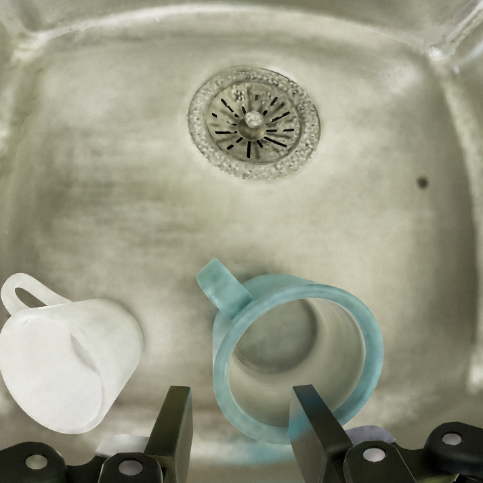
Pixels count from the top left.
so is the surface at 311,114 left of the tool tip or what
Nope.
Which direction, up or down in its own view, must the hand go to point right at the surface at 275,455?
Down.
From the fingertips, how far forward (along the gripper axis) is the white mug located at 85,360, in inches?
4.1 inches.
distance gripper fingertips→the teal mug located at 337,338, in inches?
3.6 inches.
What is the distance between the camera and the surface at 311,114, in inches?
8.7 inches.
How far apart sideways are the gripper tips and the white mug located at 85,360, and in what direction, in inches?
4.5 inches to the left.
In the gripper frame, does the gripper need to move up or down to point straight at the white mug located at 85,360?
Down.
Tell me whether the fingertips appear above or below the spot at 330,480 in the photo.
Above.
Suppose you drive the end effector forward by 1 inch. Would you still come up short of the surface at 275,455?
Yep.
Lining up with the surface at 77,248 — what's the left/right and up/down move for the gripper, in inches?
4.8 inches to the left; 2.3 inches up.
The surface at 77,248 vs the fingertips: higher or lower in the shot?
Higher.
